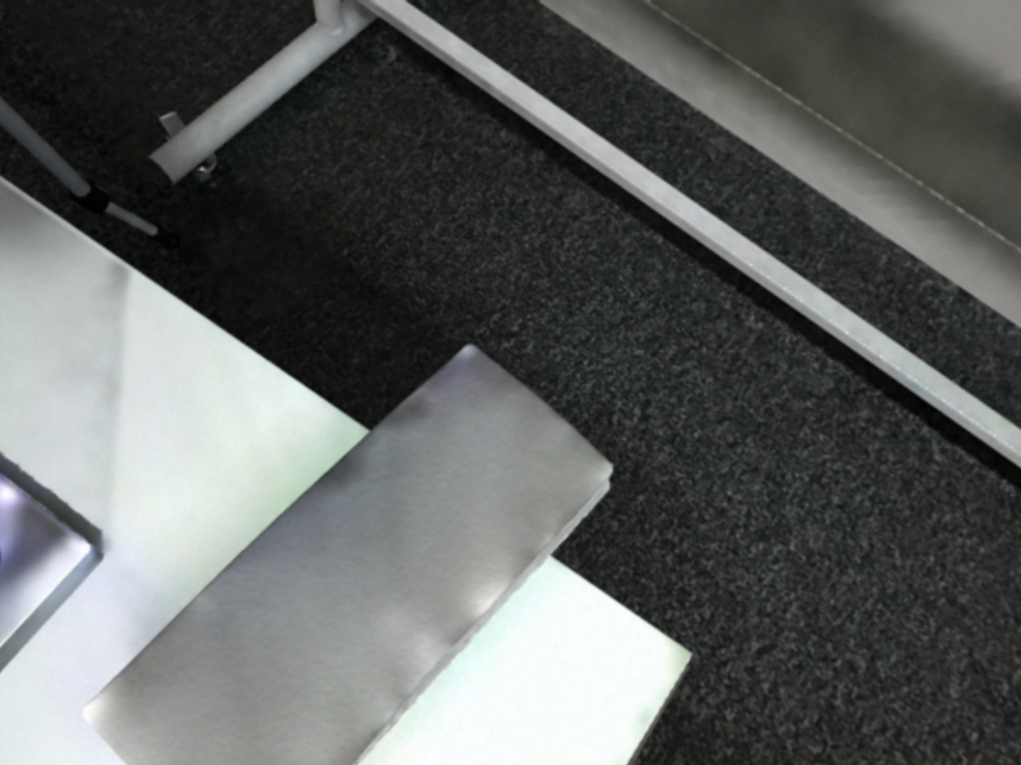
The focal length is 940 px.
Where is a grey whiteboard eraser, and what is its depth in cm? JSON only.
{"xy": [456, 522], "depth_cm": 24.5}
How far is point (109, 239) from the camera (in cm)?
111.0
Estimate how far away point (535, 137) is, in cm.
121.2
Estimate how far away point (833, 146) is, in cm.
114.5
